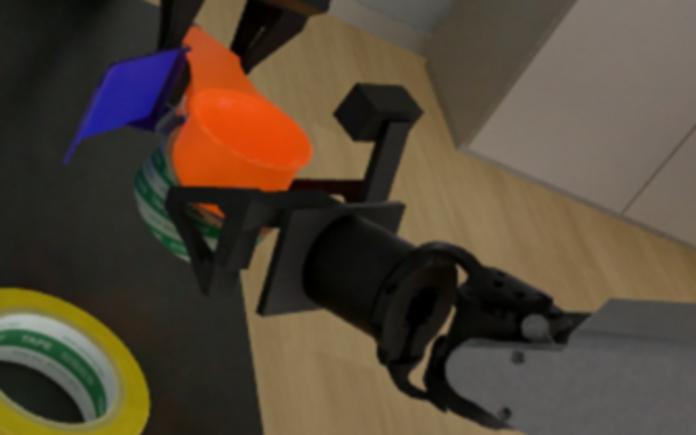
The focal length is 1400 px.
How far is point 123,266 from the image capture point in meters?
0.892

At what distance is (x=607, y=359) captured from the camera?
26.53 inches

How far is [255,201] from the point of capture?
766 mm

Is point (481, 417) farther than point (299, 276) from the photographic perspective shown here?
No

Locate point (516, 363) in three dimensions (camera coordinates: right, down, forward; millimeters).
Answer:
(83, 72, 693)

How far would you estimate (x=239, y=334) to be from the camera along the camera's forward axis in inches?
35.60

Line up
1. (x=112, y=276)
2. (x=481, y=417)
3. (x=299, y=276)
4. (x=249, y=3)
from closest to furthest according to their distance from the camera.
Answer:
(x=481, y=417) → (x=299, y=276) → (x=112, y=276) → (x=249, y=3)

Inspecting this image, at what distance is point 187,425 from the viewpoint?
31.78 inches

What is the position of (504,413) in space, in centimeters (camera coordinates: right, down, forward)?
(7.8, 9.8, 70.3)

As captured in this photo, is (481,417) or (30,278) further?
(30,278)

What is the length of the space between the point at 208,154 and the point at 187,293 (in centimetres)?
12.3

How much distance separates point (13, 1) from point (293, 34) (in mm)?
292

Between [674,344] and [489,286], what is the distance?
0.103 m

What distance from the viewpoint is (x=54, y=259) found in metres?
0.858

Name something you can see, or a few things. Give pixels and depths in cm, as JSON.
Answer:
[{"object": "yellow tape roll", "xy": [92, 373], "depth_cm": 75.9}]

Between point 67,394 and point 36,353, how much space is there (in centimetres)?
2.9

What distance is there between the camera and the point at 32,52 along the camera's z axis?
103.4 centimetres

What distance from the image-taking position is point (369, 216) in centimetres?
82.0
